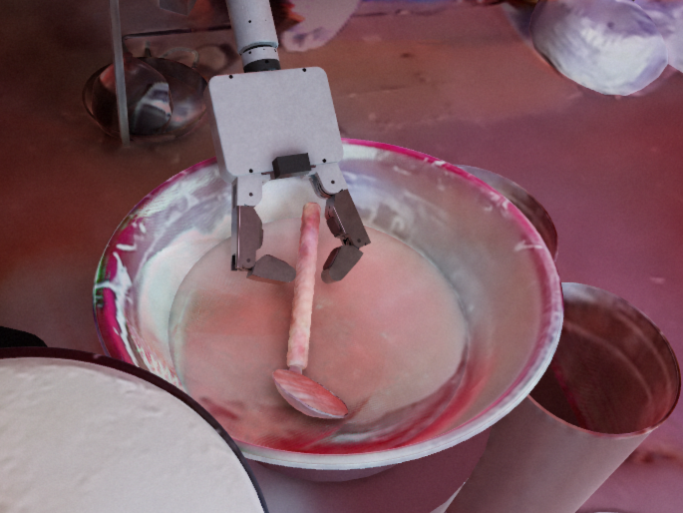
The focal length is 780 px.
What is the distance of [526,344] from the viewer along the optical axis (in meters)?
0.87

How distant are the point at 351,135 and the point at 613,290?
790 millimetres

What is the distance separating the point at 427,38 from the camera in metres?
2.46

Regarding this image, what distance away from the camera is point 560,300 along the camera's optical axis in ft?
2.89

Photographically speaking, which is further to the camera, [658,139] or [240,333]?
[658,139]

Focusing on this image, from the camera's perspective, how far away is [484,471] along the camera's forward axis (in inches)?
49.92

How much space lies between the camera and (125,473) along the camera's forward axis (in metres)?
0.60

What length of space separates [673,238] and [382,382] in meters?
1.35

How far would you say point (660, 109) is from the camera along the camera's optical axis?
2380mm

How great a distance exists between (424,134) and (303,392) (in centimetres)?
142.2

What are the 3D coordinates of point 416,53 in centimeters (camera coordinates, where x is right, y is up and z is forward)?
(22.9, 62.2, 239.3)

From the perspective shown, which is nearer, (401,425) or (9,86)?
(401,425)

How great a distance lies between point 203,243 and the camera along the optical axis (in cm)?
105.3

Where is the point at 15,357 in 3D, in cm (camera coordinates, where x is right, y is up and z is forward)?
(-27.1, -8.4, 65.1)

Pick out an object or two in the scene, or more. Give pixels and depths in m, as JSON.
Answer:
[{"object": "long handled ladle", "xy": [292, 391], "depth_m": 0.841}]

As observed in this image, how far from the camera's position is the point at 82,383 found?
0.64 meters

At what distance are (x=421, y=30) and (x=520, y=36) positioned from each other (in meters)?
0.34

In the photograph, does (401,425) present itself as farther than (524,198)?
No
